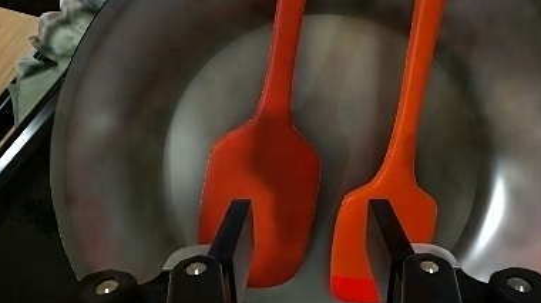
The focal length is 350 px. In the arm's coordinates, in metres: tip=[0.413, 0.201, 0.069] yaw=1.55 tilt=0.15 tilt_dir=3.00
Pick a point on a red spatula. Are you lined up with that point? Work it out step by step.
Red spatula: at (272, 154)
Where the gripper would land: (305, 166)
Offset right in the image ≈ -0.020 m
Offset up in the image ≈ 0.009 m
Image right, in the arm's axes = (cos(yaw), sin(yaw)) = (cos(1.55), sin(1.55)) = (0.021, 1.000)
Image up, in the arm's axes = (-sin(yaw), cos(yaw)) = (-1.000, 0.021)
Move = offset right × image right + offset up × image up = -0.020 × (0.021, 1.000) + 0.009 × (-1.000, 0.021) = (-0.009, -0.020) m
New position = tip + move = (0.413, 0.201) + (-0.009, -0.020) = (0.404, 0.181) m
Length of the move = √((-0.009)² + (-0.020)²) = 0.022 m
Lined up (within 0.02 m)? 0.022 ≥ 0.02, so no
